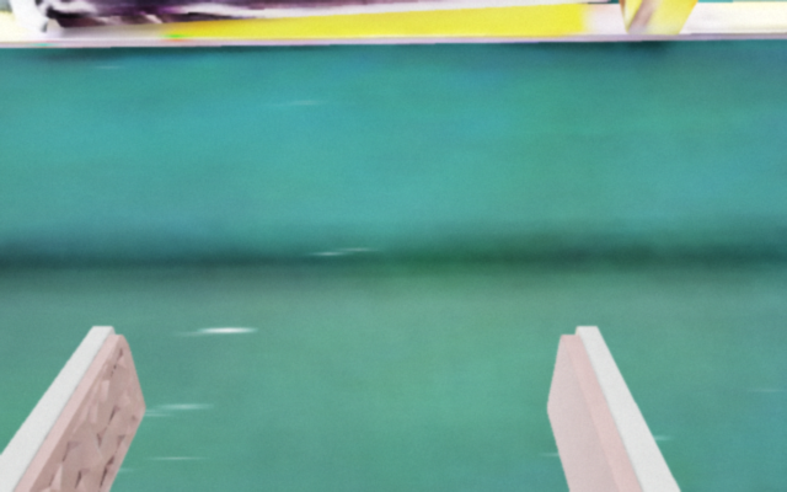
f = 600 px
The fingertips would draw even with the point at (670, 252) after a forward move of 299 mm.
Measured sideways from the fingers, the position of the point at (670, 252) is 218 mm right.
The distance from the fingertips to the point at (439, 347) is 315 mm.
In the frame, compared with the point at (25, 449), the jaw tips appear higher.
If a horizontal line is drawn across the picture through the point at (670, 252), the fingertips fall below it.
